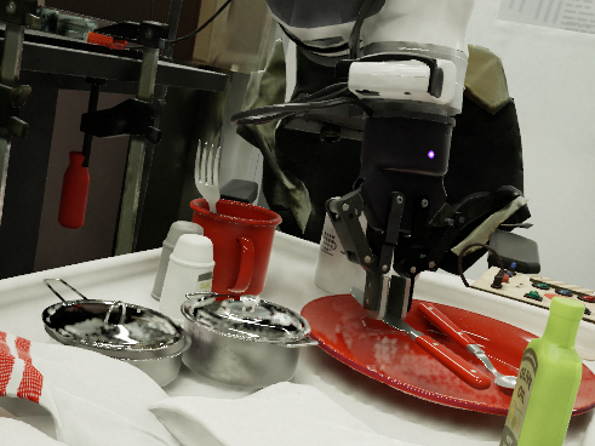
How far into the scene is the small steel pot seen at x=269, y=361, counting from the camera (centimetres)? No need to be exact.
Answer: About 58 centimeters.
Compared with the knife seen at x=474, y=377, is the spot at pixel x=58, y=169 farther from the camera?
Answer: Yes.
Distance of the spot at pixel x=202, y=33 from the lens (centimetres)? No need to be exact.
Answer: About 187 centimeters.
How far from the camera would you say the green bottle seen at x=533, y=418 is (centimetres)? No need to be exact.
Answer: About 52 centimeters.
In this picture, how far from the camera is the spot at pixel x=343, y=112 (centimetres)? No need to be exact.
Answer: About 73 centimeters.
